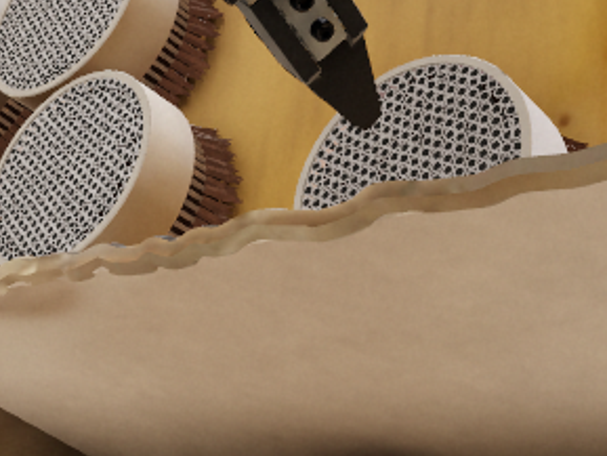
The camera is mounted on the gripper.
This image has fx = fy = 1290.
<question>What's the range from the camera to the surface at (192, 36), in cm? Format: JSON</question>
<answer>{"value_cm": 57.9}</answer>
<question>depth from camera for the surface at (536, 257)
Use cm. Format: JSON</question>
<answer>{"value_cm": 23.9}</answer>
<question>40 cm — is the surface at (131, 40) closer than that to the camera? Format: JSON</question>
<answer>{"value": false}</answer>
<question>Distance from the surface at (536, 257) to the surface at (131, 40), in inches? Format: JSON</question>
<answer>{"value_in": 13.6}</answer>
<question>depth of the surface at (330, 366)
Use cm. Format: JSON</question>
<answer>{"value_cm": 30.1}</answer>
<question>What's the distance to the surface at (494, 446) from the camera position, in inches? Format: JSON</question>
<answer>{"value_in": 13.0}</answer>
